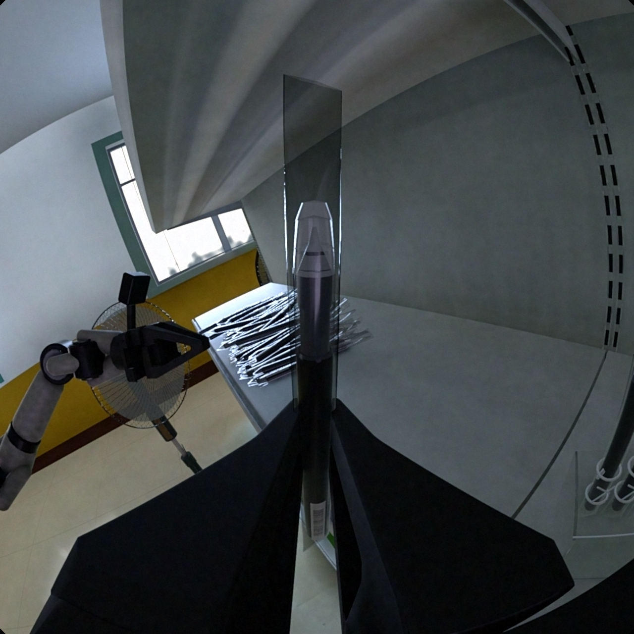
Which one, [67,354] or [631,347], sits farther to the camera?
[67,354]

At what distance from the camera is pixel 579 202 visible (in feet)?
0.581

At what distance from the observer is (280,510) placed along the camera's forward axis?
0.043m

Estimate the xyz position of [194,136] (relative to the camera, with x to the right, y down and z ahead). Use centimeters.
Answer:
(-10.7, -15.8, 22.1)

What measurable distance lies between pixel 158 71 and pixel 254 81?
76 mm

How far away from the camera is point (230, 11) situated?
8.0 centimetres

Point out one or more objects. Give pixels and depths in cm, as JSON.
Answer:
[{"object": "pedestal fan", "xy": [162, 396], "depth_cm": 98.5}, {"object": "black pen", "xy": [308, 259], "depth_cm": 5.8}]

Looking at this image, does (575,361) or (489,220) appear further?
(489,220)

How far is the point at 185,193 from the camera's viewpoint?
17.64 inches

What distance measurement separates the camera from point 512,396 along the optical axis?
21.3cm

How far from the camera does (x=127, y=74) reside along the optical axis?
3.66 inches

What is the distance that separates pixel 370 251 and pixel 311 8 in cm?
39.2

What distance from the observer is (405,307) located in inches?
17.97

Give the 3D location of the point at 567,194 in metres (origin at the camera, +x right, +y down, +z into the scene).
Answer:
(0.212, -0.104, 0.183)

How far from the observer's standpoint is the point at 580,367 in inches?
7.90

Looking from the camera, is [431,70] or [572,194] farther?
[431,70]

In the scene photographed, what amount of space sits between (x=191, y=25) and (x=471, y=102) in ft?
0.824

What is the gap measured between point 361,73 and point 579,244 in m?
0.237
